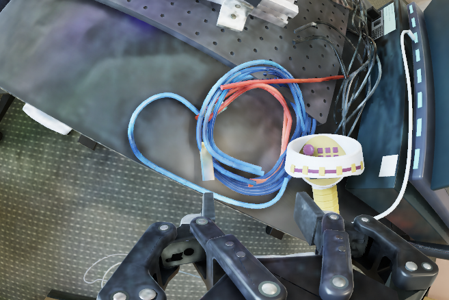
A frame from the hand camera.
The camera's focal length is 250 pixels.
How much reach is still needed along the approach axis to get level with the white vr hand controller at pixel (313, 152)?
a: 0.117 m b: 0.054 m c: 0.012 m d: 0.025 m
a
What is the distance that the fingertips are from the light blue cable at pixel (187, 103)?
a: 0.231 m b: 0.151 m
b
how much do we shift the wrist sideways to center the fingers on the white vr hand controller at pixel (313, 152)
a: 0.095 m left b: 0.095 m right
b
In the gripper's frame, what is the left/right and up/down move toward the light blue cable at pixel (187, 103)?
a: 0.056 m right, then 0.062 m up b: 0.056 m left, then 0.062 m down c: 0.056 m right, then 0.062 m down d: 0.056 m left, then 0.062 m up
d
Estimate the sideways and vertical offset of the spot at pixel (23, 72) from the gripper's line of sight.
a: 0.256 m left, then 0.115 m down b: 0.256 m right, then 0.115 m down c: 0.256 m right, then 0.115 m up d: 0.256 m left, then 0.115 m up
d
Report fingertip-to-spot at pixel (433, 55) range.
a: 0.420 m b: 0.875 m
a
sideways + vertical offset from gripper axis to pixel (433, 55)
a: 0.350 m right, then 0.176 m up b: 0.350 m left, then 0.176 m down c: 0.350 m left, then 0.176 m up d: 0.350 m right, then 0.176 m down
a
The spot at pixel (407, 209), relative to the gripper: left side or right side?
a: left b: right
b
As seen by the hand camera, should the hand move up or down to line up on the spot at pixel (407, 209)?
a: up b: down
b
